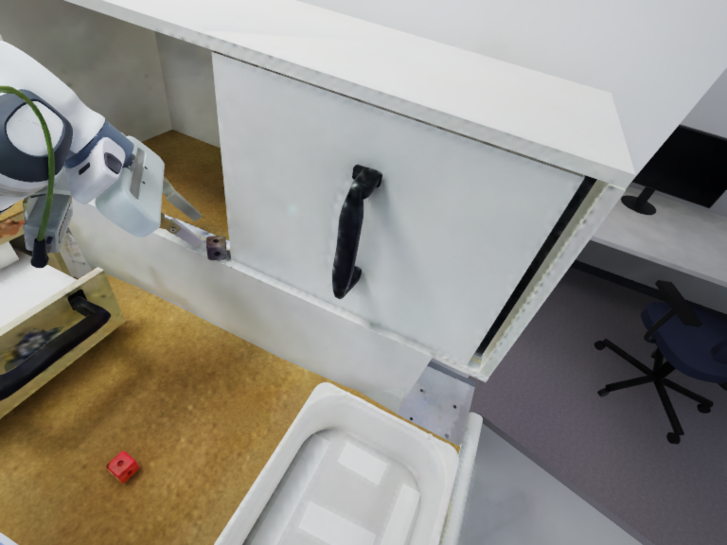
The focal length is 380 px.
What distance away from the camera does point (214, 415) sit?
0.77 metres

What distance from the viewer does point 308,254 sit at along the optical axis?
65.8 centimetres

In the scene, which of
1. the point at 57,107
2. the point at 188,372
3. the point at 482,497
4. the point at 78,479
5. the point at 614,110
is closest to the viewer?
the point at 57,107

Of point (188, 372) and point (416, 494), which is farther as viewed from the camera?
point (188, 372)

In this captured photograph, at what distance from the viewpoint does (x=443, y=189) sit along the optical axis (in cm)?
49.1

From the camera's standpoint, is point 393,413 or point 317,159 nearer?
point 317,159

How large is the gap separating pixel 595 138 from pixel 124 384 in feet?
3.04

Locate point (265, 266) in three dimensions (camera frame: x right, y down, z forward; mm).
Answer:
(-185, -12, 723)

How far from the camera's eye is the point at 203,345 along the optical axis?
883 mm

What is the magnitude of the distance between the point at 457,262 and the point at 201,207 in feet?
1.96

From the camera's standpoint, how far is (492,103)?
19.36 inches

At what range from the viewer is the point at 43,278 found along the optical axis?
31.61 inches

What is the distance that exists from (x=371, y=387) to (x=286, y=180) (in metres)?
0.48

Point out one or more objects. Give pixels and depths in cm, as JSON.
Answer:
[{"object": "red block", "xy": [115, 467], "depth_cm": 64.9}, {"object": "sliding cabinet door", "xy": [326, 205], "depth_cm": 58.1}]

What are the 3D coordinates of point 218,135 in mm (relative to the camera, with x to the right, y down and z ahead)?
(-393, -370, 1036)

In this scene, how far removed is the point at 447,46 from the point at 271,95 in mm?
373

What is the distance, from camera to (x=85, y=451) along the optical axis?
0.69m

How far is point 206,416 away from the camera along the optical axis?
767 mm
